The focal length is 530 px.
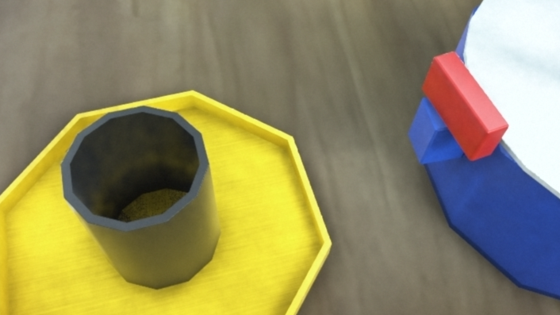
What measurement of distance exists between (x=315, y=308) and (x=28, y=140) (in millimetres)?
209

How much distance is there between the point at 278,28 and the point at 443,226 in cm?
18.8

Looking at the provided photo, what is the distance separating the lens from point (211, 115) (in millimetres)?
346

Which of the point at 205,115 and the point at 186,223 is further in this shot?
the point at 205,115

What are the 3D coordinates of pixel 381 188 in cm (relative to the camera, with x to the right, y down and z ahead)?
(6.2, 1.9, 32.6)

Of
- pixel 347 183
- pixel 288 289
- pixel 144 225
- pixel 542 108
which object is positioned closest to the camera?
pixel 144 225

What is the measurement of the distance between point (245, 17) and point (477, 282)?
0.247 meters

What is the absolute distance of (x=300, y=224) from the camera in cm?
30.6

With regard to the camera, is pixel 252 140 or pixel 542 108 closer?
pixel 542 108

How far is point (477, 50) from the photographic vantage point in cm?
27.2

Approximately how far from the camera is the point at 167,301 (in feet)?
0.922

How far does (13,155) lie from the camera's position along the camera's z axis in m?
0.331

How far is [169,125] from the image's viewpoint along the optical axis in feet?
0.844

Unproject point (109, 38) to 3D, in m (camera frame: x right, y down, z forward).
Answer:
(-0.124, -0.087, 0.386)

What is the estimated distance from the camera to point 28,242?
29.6 centimetres

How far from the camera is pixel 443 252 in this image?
0.304 m
